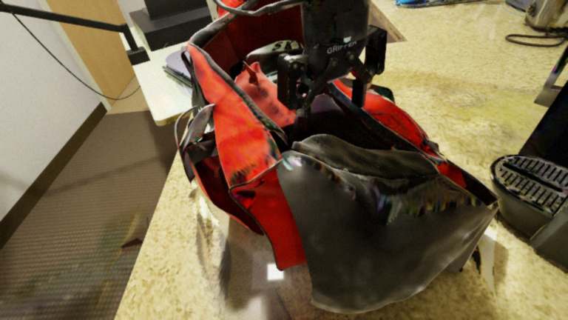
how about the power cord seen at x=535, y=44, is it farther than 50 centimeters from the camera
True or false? True
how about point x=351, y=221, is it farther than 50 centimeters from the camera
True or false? False
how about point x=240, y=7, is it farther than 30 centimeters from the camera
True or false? True
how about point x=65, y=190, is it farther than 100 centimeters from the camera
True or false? True
